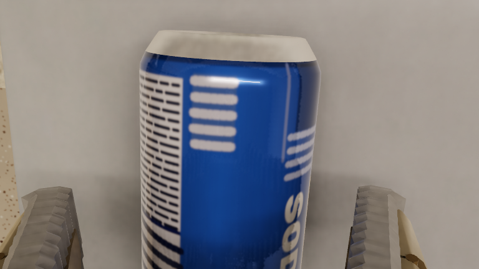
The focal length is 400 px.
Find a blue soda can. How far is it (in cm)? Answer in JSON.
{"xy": [237, 190], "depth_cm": 12.5}
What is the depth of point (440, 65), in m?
0.181
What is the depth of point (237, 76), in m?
0.116
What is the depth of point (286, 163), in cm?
13.0
